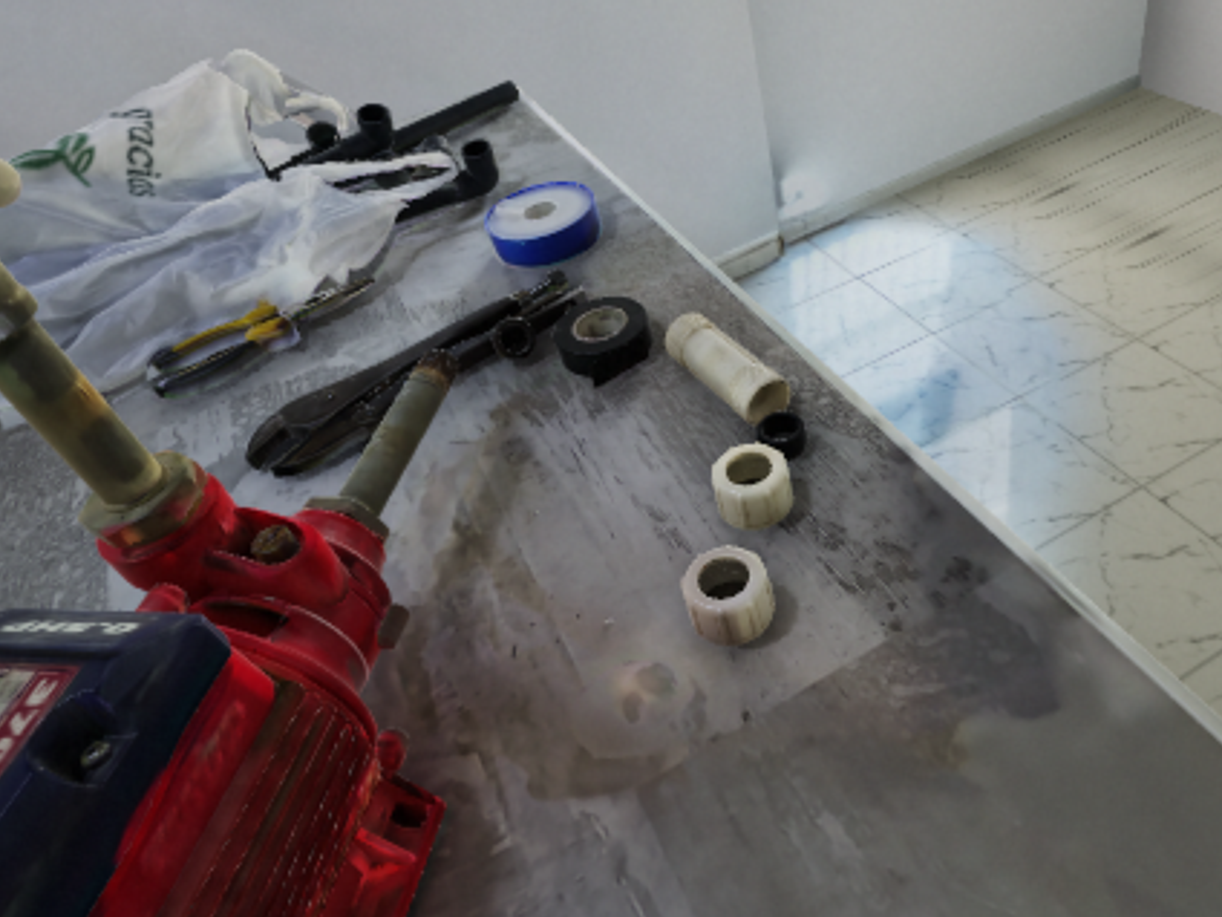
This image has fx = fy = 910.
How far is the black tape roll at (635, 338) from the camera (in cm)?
56.5
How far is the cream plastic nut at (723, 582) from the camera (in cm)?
39.4
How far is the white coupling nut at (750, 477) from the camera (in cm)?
45.0
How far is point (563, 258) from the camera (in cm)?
67.1
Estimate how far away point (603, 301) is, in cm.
59.1
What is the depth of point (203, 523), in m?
0.325
